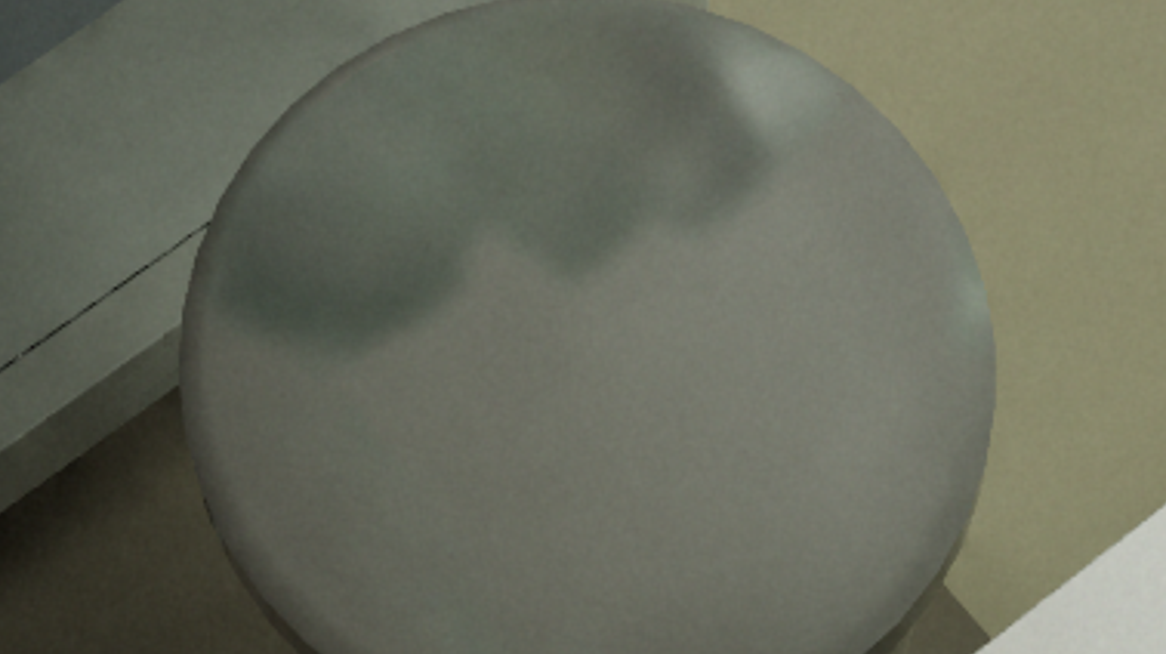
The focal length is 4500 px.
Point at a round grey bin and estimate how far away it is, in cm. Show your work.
Location: (461, 353)
Edge pixels: (182, 401), (909, 644)
Apparent size = sqrt((909 - 182)^2 + (644 - 401)^2) = 767 px
Real size ≈ 24.8 cm
Distance from the camera = focal length * real size / apparent size = 4500 * 24.8 / 767 = 145.5 cm
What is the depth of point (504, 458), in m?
1.440
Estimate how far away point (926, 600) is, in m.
1.458
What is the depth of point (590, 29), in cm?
150.3
